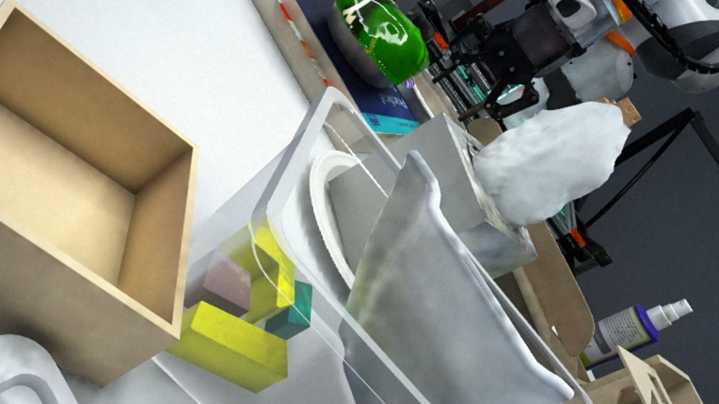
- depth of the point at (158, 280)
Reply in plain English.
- Its depth is about 32.2 cm.
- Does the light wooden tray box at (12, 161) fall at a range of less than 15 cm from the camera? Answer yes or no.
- No
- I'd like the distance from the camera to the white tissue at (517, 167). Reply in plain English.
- About 57.0 cm.
